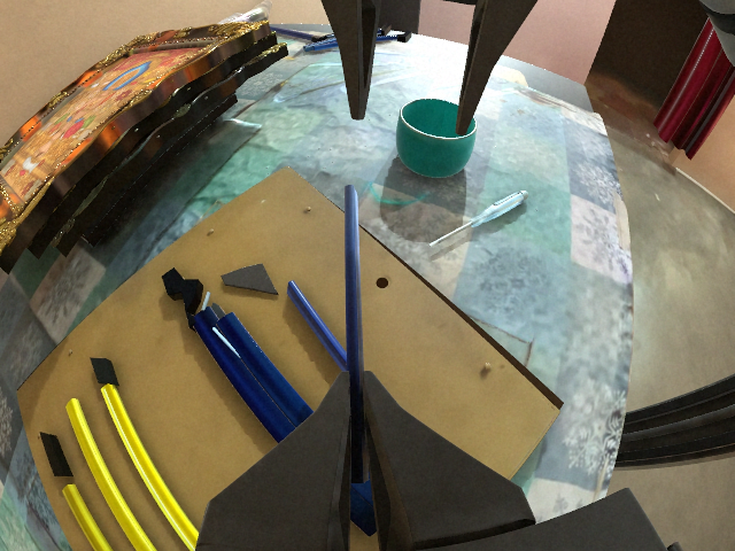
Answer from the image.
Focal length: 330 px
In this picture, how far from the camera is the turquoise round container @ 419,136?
about 25.7 cm
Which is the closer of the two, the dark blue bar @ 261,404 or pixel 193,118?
the dark blue bar @ 261,404
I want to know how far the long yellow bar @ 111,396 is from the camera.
about 16.3 cm
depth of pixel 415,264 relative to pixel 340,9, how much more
about 15.7 cm
